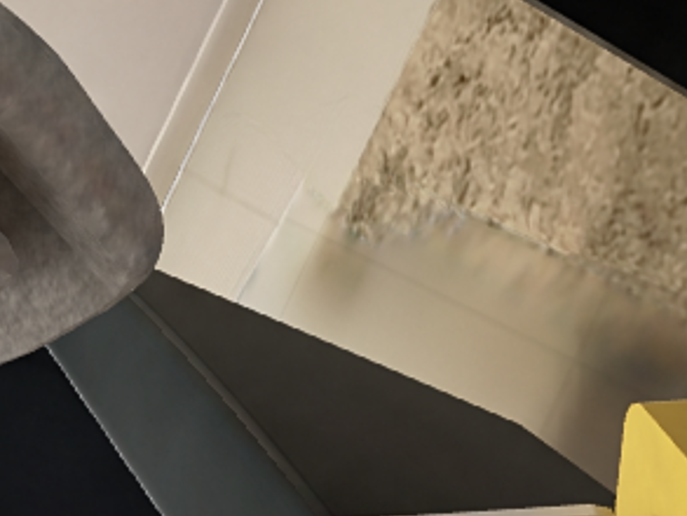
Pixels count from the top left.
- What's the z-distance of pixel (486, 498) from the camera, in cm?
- 86.7 cm
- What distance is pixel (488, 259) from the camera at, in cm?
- 167.8 cm
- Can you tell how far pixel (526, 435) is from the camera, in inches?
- 48.6 in
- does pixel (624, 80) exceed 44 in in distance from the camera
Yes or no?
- yes
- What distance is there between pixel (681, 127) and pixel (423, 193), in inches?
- 17.0 in
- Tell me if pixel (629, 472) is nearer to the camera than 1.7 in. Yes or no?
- no
